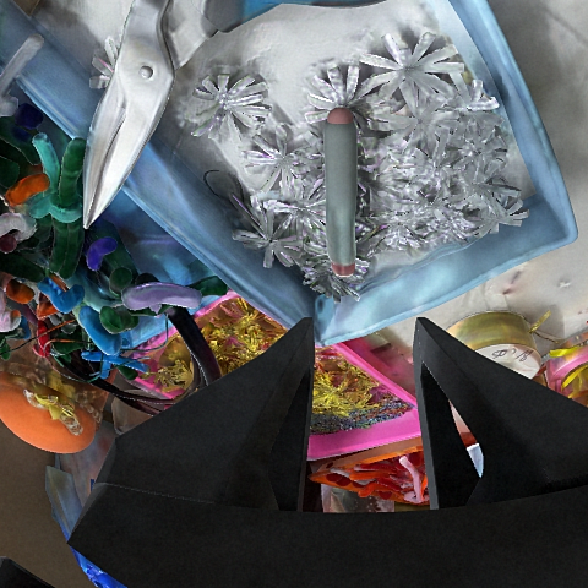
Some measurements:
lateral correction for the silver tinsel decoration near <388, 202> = right
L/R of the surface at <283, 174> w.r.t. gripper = left
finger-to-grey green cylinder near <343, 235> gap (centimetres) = 4.7
